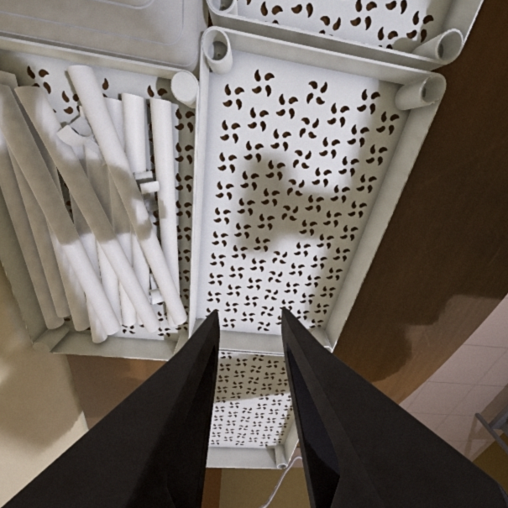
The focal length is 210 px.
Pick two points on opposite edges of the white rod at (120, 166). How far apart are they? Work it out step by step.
Real size ≈ 26.0 cm
Opposite edges: (78, 65), (185, 321)
Size in the image = √((185 - 78)² + (321 - 65)²) = 277 px
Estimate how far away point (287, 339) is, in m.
0.088
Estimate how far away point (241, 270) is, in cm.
27.2
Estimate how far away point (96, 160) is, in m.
0.199
